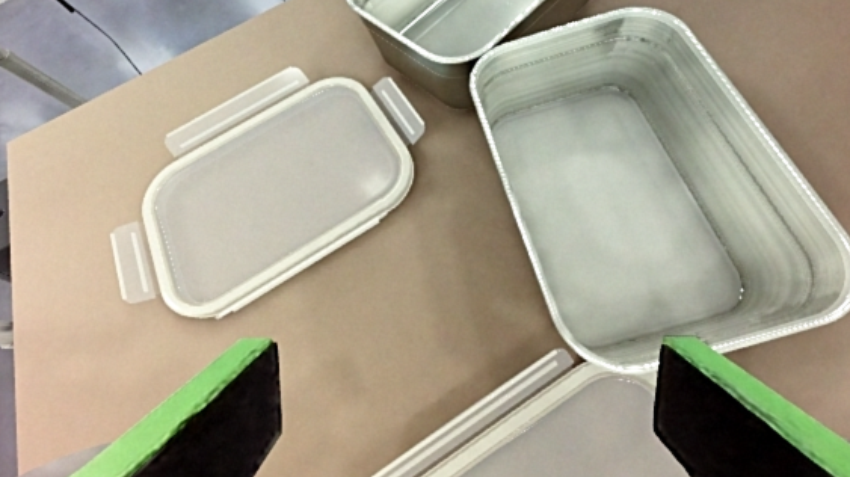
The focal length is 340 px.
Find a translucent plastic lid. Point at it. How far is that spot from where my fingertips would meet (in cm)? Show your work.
Where the fingertips would meet: at (466, 352), depth ≈ 9.1 cm
Translucent plastic lid: at (316, 192), depth ≈ 24.3 cm
Ahead = object depth - fingertip depth = 24.3 - 9.1 = 15.2 cm
Right of the fingertips ≈ -10.0 cm
Down from the fingertips ≈ -5.3 cm
Straight-line distance = √(ahead² + right² + down²) = √(15.2² + (-10.0)² + (-5.3)²) = 19.0 cm
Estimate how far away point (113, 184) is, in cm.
28.2
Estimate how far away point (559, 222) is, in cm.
22.1
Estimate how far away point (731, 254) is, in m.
0.198
